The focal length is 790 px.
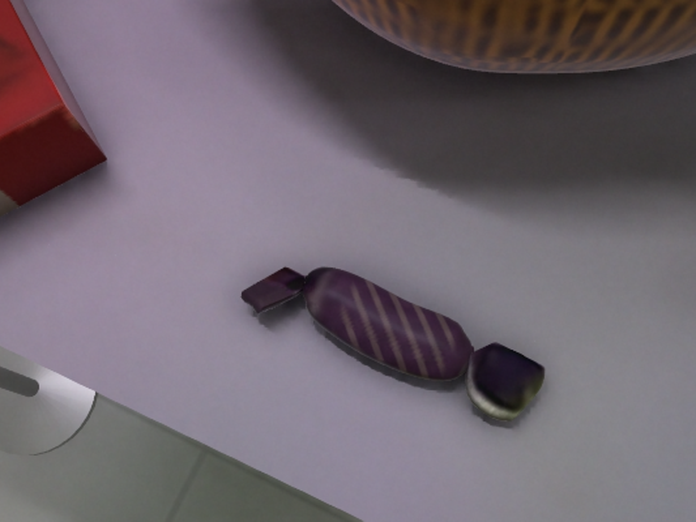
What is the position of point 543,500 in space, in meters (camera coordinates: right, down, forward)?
(0.053, 0.065, 0.214)

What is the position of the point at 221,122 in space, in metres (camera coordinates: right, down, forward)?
(-0.040, -0.044, 0.254)

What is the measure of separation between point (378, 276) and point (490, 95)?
0.228ft

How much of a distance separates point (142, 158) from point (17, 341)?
0.07m

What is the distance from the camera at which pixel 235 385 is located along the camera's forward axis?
22.7 centimetres

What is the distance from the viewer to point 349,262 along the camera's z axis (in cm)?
23.7

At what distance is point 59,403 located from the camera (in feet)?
3.17

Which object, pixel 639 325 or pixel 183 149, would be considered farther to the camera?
pixel 183 149

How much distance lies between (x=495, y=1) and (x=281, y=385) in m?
0.12

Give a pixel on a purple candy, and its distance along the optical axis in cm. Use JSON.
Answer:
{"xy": [388, 317], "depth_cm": 21.8}

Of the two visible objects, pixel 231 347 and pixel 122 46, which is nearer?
pixel 231 347

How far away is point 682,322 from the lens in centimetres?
22.7

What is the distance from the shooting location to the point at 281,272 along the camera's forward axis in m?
0.23

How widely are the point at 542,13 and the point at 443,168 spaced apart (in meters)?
0.07

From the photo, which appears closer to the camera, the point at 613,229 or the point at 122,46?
the point at 613,229

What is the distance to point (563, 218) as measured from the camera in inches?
9.37

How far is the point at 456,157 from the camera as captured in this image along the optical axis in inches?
9.68

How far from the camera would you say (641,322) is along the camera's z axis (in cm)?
22.7
